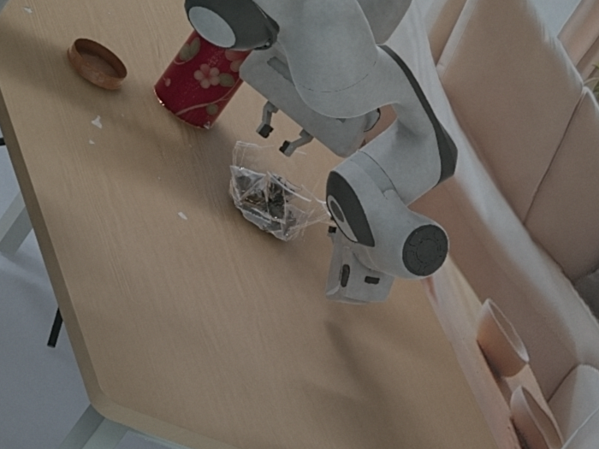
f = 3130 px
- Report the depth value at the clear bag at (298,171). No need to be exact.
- Approximately 439 centimetres
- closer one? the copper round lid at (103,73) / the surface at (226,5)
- The surface at (226,5)
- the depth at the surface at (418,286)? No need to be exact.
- Approximately 450 centimetres
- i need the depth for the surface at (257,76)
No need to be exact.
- Approximately 433 centimetres
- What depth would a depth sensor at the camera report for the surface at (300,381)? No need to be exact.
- Approximately 405 centimetres
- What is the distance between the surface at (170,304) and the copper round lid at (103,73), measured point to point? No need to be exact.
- Approximately 55 centimetres
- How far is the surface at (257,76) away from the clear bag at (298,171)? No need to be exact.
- Approximately 15 centimetres
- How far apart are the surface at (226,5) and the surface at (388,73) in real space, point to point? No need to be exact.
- Approximately 26 centimetres
